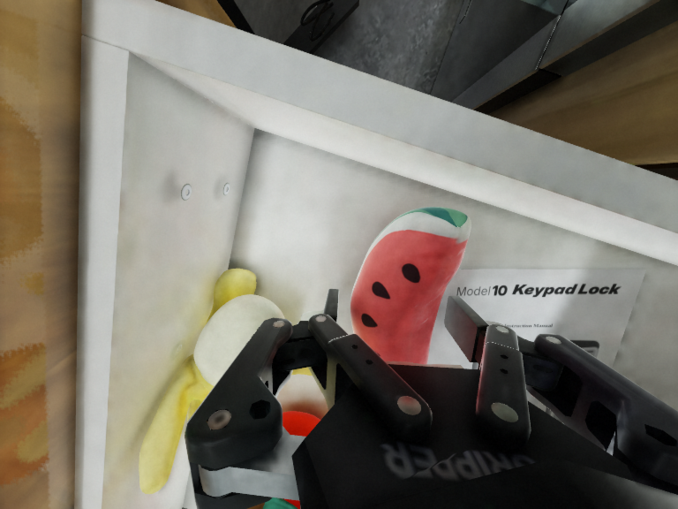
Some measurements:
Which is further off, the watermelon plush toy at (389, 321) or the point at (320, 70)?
The more distant is the watermelon plush toy at (389, 321).
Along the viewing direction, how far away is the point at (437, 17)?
Its depth is about 720 millimetres.
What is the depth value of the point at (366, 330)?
The depth is 141 millimetres.
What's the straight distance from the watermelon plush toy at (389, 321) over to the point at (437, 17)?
About 966 millimetres.
